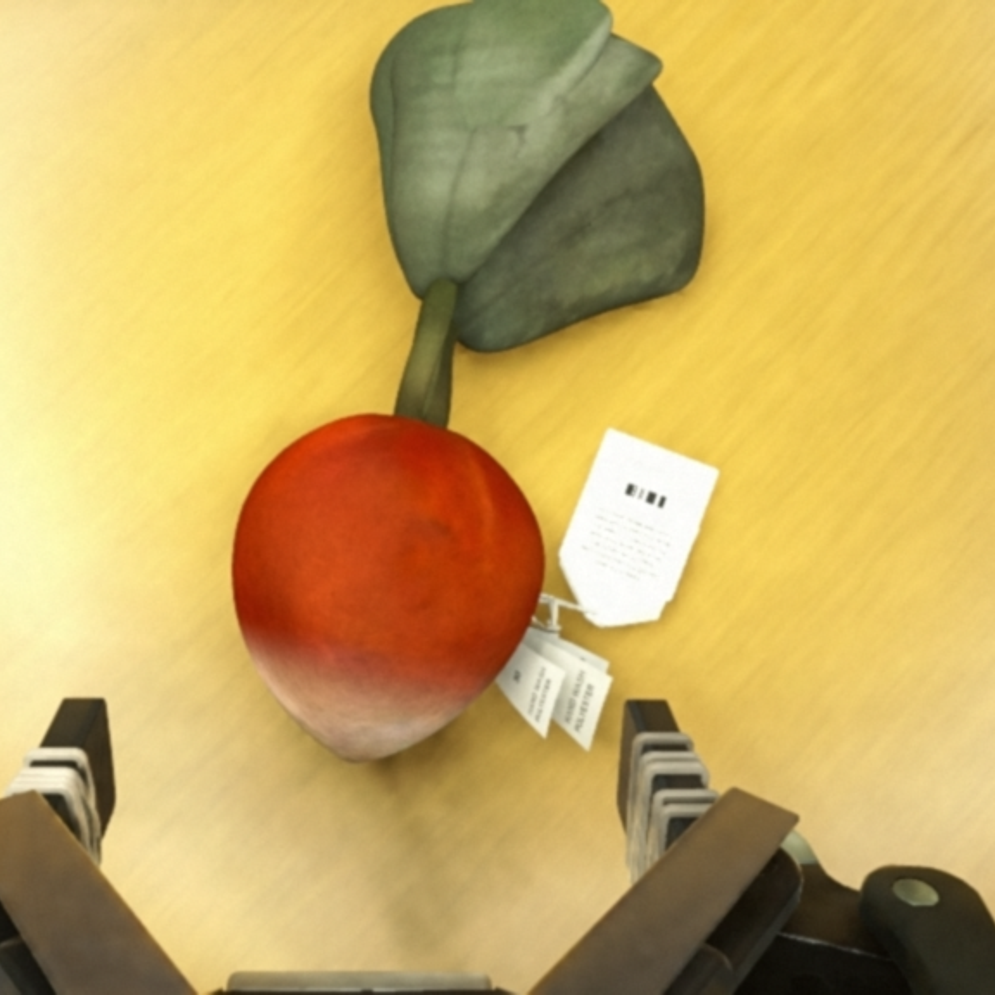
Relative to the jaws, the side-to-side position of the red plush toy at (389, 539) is 0.5 cm to the right.
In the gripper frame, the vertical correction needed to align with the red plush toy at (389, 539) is 1.5 cm up.
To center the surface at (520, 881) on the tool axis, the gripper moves 4.0 cm to the right and 9.2 cm down.
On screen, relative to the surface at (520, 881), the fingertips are higher.
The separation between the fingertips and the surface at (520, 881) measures 12.0 cm.
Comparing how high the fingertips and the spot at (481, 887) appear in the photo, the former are higher.
